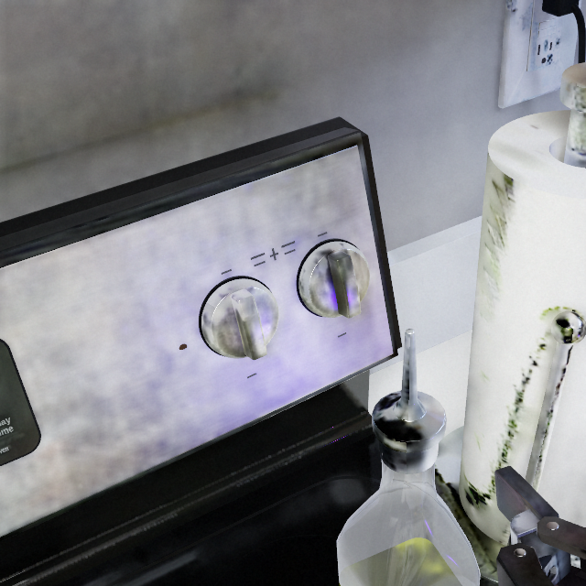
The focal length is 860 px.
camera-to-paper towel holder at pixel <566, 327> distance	461 mm
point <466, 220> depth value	776 mm
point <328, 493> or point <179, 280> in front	point <179, 280>
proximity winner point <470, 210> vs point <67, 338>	point <67, 338>
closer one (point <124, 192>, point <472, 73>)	point <124, 192>
